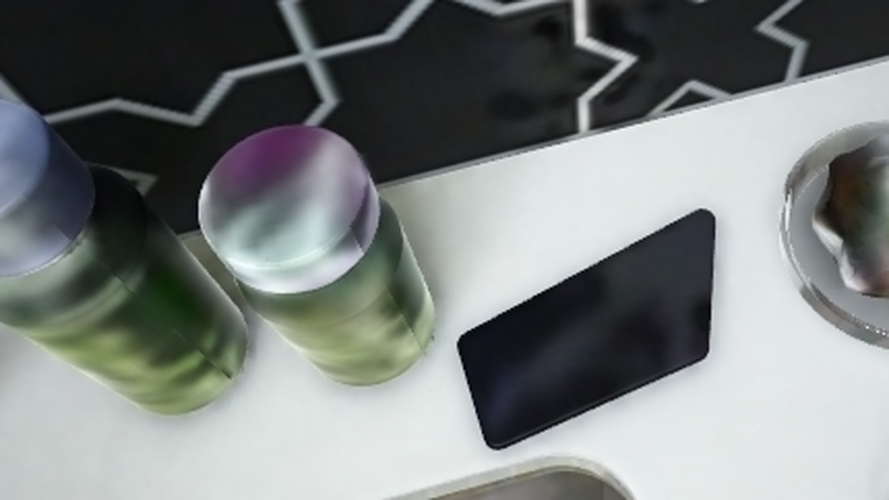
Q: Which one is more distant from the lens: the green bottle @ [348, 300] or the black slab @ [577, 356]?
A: The black slab
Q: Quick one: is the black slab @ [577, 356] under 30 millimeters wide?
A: No
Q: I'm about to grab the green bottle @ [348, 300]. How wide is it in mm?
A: 62 millimeters
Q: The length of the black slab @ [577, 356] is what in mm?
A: 118 millimeters
